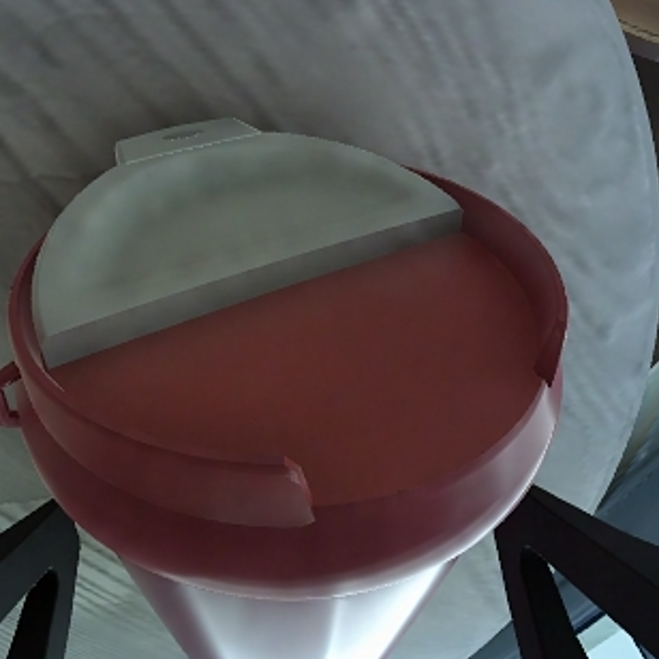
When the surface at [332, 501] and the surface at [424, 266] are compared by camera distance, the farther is the surface at [424, 266].
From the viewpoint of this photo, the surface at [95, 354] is 7 cm away.
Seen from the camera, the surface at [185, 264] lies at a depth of 8 cm.
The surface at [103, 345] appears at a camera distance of 7 cm.
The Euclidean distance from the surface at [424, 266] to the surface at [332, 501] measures 5 cm.
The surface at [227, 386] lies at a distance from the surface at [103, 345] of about 2 cm.
